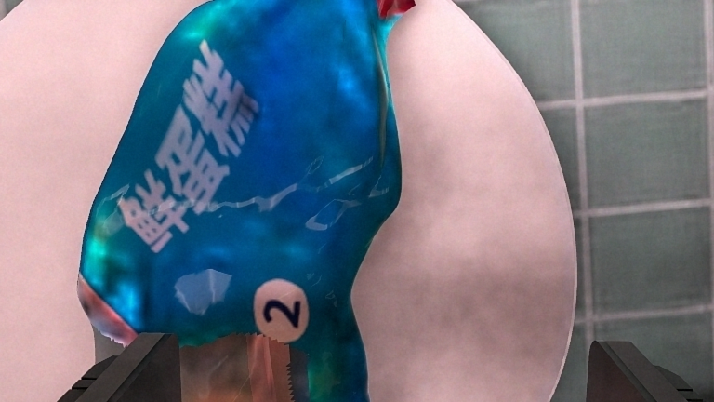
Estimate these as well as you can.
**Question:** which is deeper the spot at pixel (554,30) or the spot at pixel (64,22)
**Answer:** the spot at pixel (554,30)

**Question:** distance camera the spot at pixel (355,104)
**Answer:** 182 mm

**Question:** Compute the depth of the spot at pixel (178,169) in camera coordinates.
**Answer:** 174 mm

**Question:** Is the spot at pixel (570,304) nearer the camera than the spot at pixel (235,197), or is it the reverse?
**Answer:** the spot at pixel (235,197)

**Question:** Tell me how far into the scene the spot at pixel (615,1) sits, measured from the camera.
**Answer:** 236 mm

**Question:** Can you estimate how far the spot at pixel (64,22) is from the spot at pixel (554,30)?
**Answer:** 158 mm

